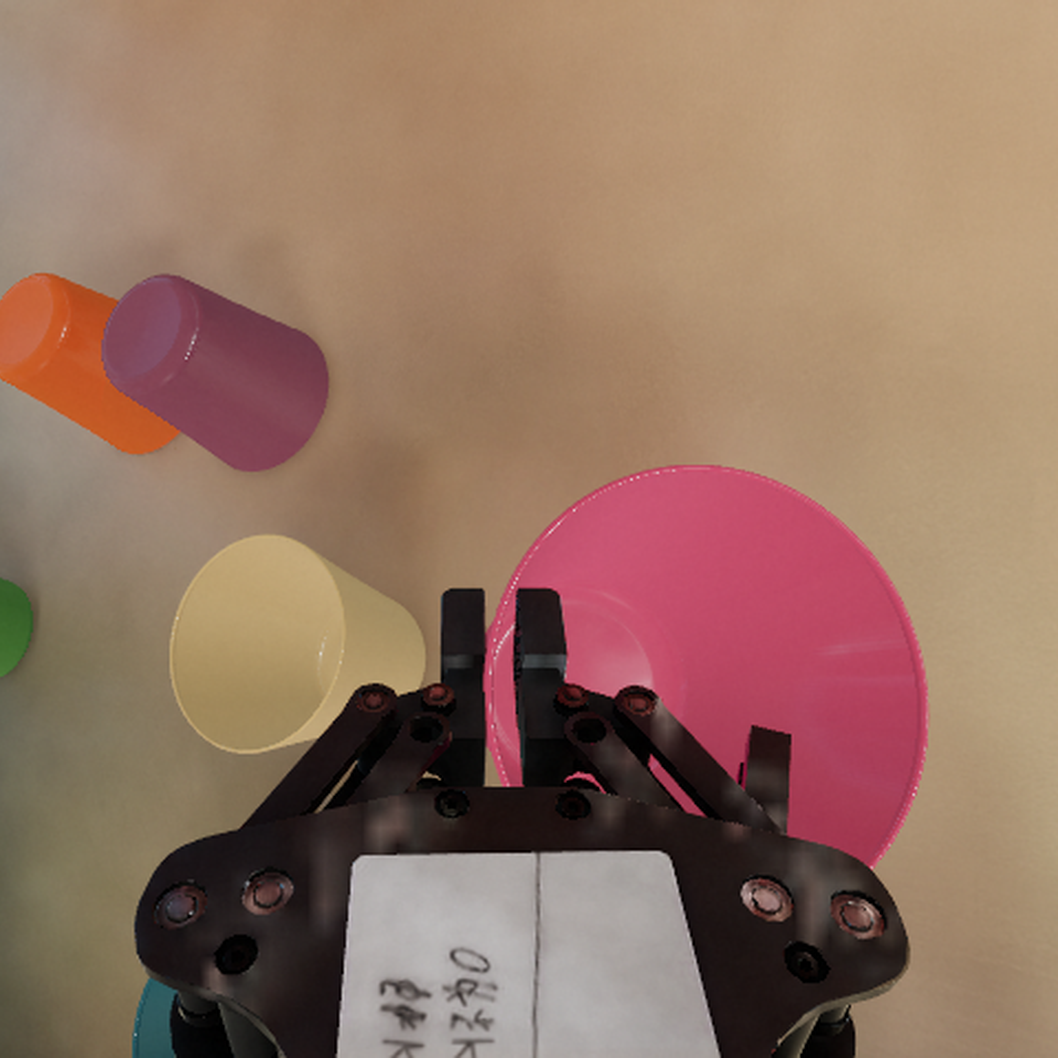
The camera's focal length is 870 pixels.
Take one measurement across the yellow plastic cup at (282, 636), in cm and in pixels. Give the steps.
True span ≈ 8.5 cm
Edges: (174, 690), (378, 590)
Span in the image = √((378 − 174)² + (690 − 590)²) = 227 px
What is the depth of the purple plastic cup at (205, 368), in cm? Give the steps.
True span ≈ 10.5 cm
Edges: (108, 320), (317, 424)
Span in the image = √((317 − 108)² + (424 − 320)²) = 233 px
Distance from the camera = focal length × true span ÷ span in the image = 870 × 10.5 ÷ 233 = 39.2 cm
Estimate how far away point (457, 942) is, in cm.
10.0
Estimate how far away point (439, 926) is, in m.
0.101
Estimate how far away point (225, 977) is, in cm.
9.6
